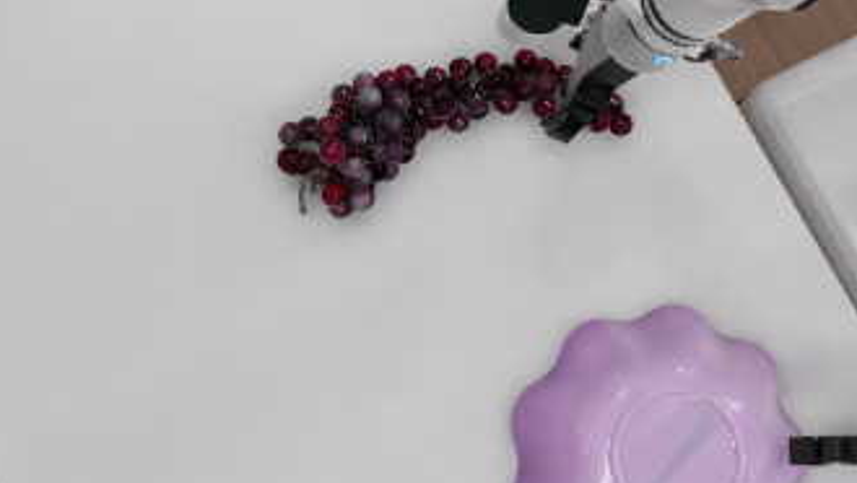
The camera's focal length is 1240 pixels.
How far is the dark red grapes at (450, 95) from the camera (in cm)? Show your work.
Real span ≈ 19.7 cm
Edge pixels: (298, 176), (534, 52)
Span in the image = √((534 − 298)² + (176 − 52)²) = 267 px
Depth = focal length × real span ÷ span in the image = 1240 × 19.7 ÷ 267 = 91.5 cm
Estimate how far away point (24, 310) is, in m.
0.860
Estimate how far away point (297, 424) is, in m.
0.870
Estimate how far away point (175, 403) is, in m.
0.860
